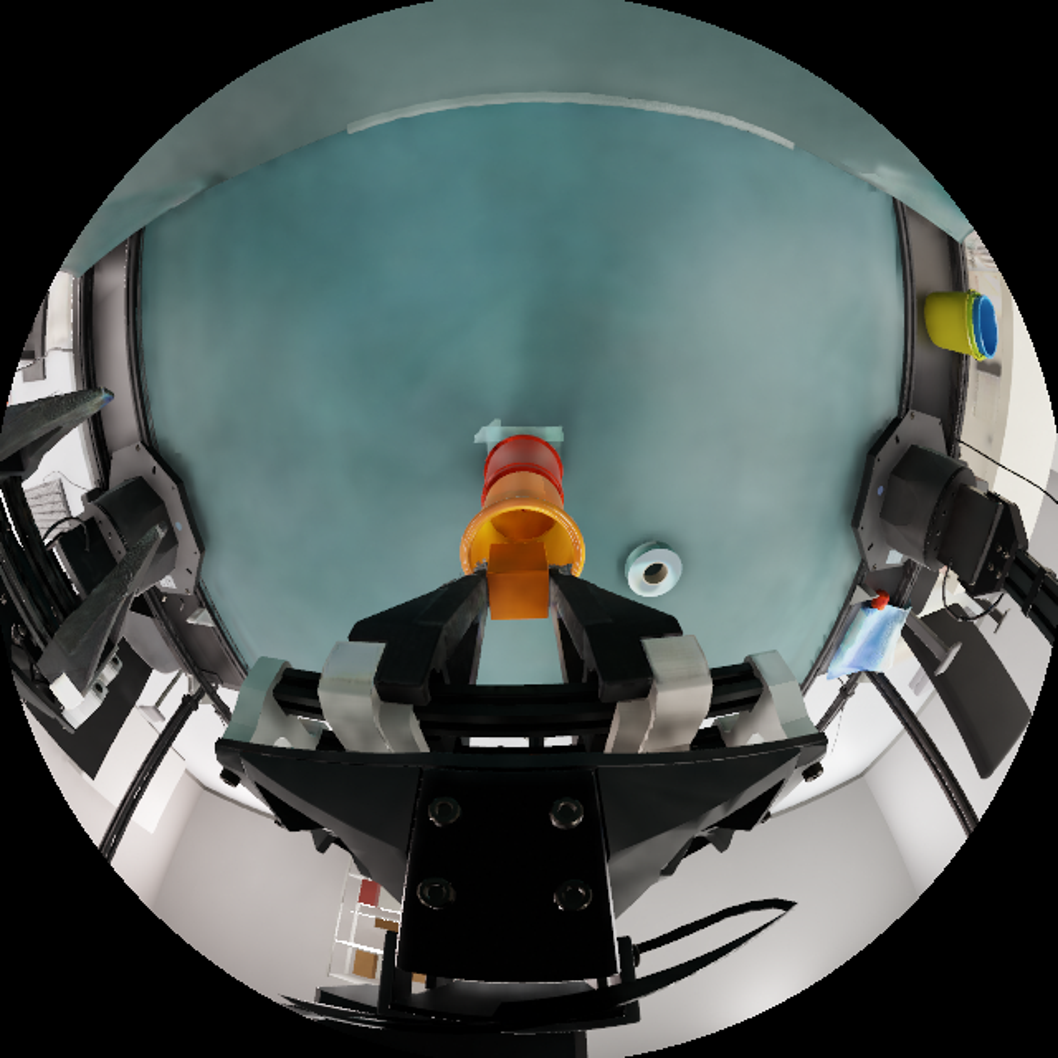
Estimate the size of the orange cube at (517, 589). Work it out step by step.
Physical span ≈ 3.4 cm
Edges: (517, 542), (517, 619)
Span in pixels = 619 − 542 = 77 px
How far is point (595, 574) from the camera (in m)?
0.34
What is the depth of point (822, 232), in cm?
18.4
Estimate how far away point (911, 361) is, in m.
0.21
